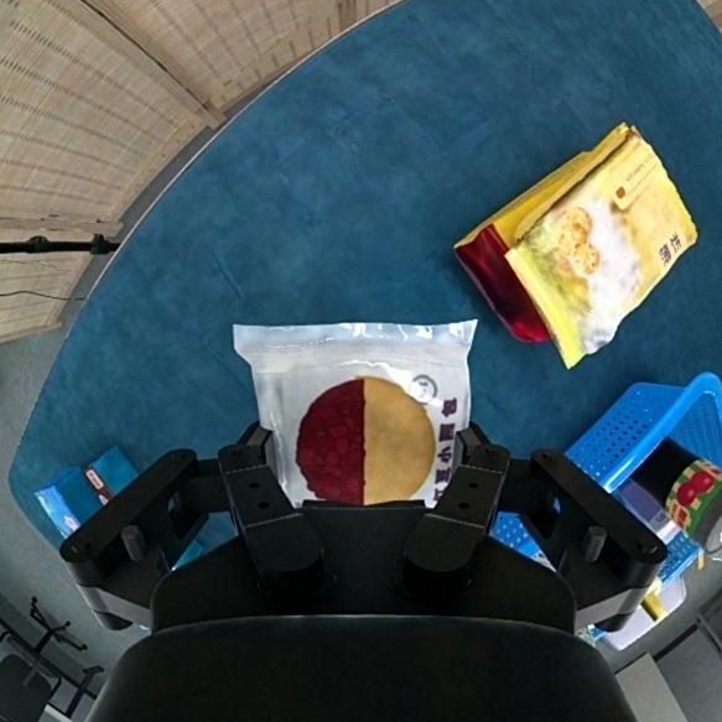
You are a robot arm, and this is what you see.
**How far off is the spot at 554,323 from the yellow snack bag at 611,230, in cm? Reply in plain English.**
It's about 7.0 cm.

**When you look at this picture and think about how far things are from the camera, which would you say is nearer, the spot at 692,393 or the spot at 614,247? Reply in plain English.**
The nearer one is the spot at 614,247.

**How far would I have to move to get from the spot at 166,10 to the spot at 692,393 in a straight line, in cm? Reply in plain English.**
It's about 93.6 cm.

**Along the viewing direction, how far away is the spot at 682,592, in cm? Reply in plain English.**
About 38.8 cm.

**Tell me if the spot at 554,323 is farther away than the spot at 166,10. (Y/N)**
N

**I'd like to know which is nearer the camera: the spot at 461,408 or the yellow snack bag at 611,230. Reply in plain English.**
Looks like the spot at 461,408.

